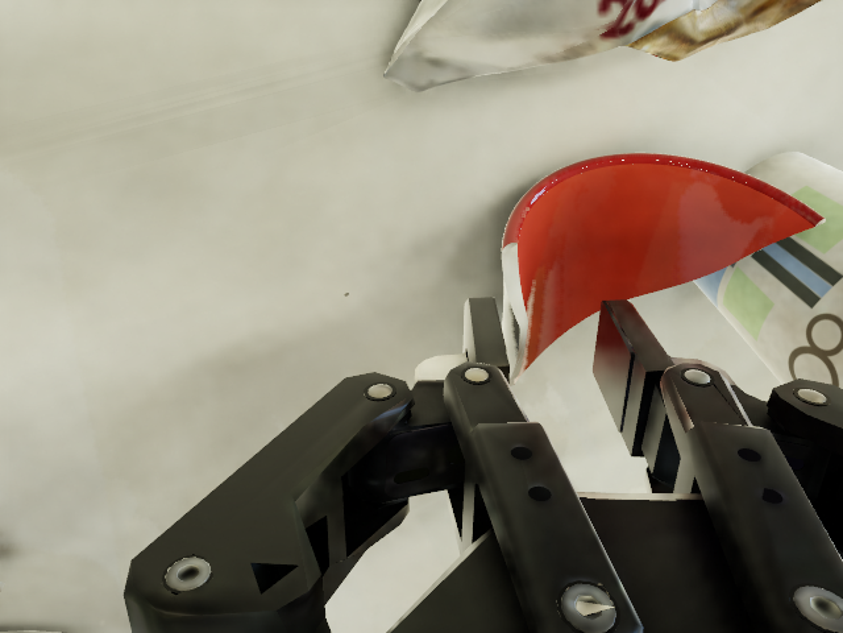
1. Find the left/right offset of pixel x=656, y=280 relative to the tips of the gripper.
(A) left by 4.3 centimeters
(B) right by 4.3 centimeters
(B)
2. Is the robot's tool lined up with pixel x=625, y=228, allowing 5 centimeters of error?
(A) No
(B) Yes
(B)
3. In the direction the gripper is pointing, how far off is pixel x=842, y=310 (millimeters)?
15 millimeters
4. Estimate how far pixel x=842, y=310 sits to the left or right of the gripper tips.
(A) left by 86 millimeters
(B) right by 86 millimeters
(B)
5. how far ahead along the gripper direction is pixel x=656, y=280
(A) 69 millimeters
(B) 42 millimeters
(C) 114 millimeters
(B)
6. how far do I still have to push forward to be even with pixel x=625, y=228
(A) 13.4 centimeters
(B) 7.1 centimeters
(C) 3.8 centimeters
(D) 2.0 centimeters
(C)
